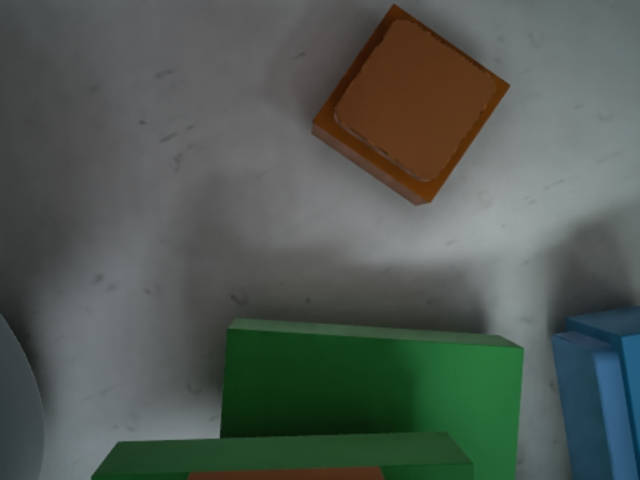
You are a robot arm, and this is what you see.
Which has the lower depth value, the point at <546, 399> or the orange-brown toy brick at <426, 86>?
the orange-brown toy brick at <426, 86>
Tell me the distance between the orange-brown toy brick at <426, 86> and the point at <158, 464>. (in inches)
3.6 in
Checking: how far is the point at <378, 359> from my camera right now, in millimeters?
153 mm
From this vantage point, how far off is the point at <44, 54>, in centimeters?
17.4 cm
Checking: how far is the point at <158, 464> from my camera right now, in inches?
4.8 in
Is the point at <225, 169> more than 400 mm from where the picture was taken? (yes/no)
no
